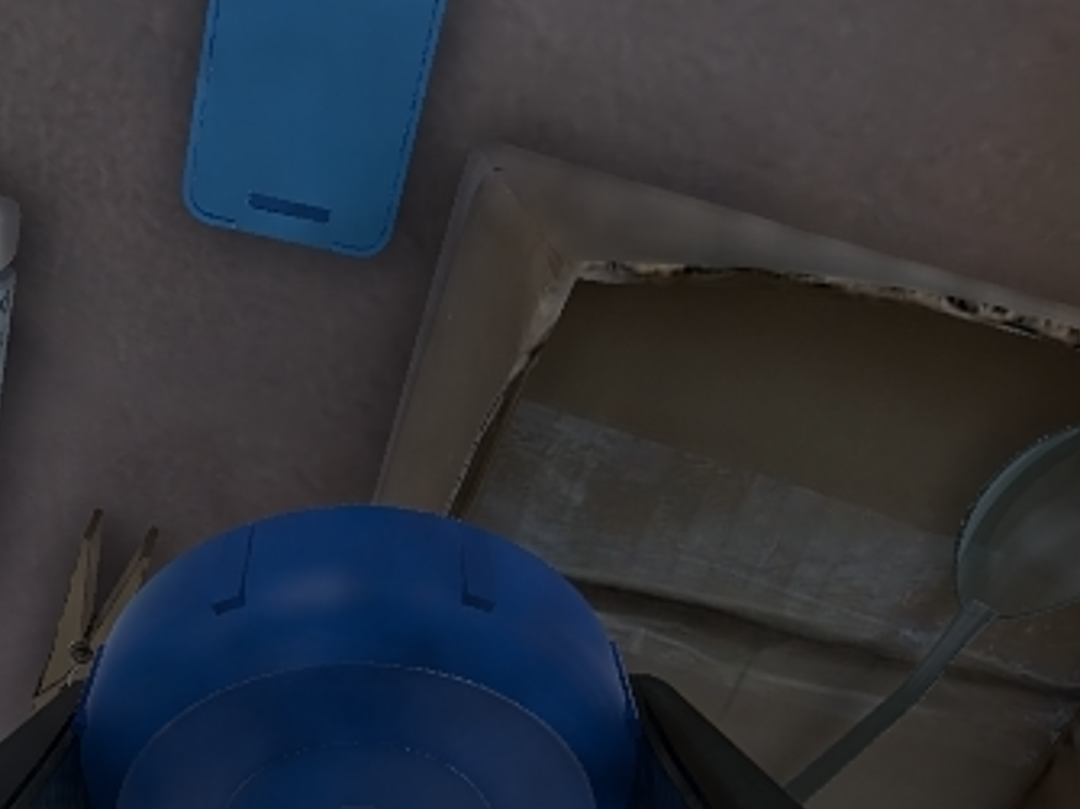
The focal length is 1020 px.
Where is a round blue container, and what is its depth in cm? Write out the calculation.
Position in the image: (398, 717)
Opposite edges: (81, 742), (635, 742)
Span in pixels = 635 - 81 = 554 px
True span ≈ 4.5 cm
Depth = focal length × true span / span in pixels = 1020 × 4.5 / 554 = 8.3 cm
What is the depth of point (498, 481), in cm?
20.1
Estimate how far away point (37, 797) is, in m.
0.07
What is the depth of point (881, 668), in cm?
22.4
